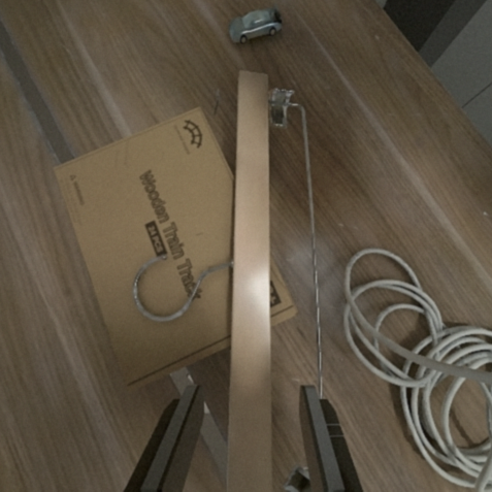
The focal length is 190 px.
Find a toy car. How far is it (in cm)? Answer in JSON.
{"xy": [258, 23], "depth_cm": 25.0}
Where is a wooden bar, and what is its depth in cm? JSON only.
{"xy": [253, 166], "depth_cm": 15.9}
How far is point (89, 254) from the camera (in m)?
0.16
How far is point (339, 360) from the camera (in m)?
0.21
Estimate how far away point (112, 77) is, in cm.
25.7
